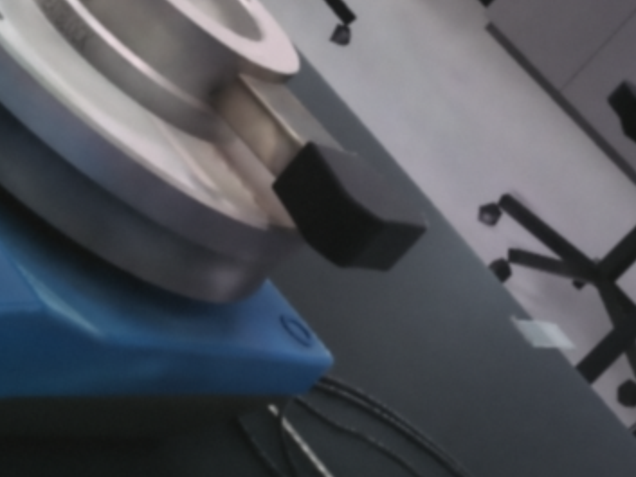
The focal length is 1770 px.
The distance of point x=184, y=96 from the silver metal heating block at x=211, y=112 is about 0.4 inches.
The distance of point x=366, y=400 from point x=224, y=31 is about 10.2 inches.
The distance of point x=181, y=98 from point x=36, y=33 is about 1.6 inches.
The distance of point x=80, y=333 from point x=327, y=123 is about 22.7 inches.
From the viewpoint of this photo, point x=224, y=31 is 18.3 inches away.
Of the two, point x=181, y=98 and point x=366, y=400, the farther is point x=366, y=400.
